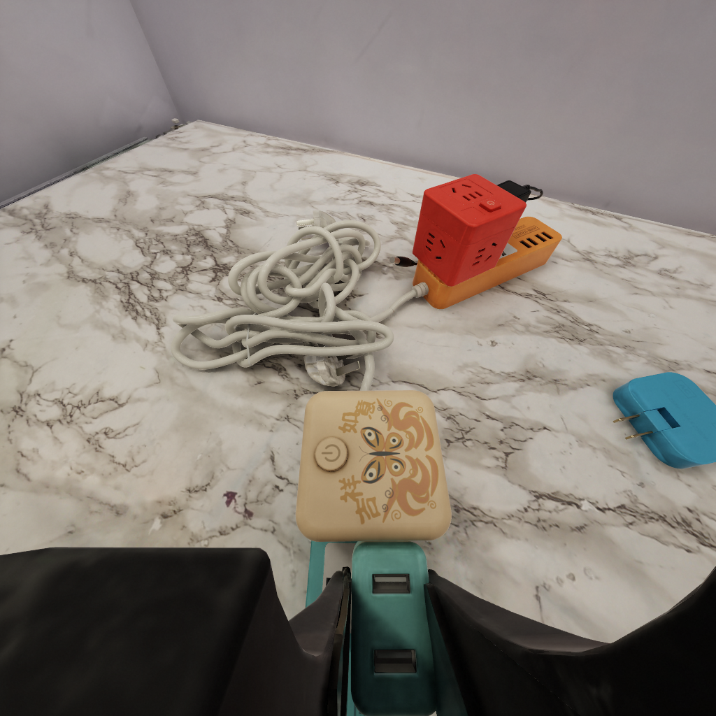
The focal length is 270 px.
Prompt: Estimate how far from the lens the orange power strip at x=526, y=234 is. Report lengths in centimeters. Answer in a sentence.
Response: The depth of the orange power strip at x=526, y=234 is 28.9 centimeters.

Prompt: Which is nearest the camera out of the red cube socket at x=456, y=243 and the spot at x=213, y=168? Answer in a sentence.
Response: Of the red cube socket at x=456, y=243 and the spot at x=213, y=168, the camera is closer to the red cube socket at x=456, y=243.

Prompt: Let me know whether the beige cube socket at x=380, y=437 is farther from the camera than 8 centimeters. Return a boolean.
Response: True

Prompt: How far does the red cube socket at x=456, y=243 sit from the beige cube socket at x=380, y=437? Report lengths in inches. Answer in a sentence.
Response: The distance separating the beige cube socket at x=380, y=437 and the red cube socket at x=456, y=243 is roughly 6.9 inches.

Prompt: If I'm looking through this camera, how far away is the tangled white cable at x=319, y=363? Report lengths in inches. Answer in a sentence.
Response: From where the picture was taken, the tangled white cable at x=319, y=363 is about 8.1 inches away.

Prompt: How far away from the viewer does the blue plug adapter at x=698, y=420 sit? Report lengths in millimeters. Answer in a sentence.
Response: The range from the camera to the blue plug adapter at x=698, y=420 is 195 millimeters.

